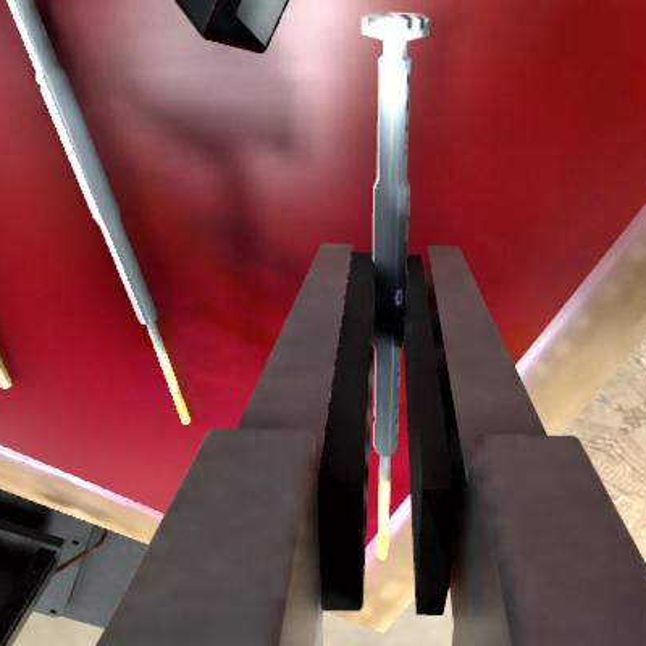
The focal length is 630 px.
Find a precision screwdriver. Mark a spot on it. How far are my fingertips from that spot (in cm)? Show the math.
Where the fingertips would meet: pixel (388, 294), depth ≈ 8.4 cm
Precision screwdriver: pixel (391, 121), depth ≈ 6.9 cm
Forward = object depth − fingertip depth = 6.9 − 8.4 = -1.5 cm
Right of the fingertips ≈ 0.0 cm
Down from the fingertips ≈ -1.8 cm
Total distance = √(forward² + right² + down²) = √((-1.5)² + 0.0² + (-1.8)²) = 2.3 cm
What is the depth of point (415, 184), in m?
0.11
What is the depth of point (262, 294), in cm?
11.5
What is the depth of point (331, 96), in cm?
10.0
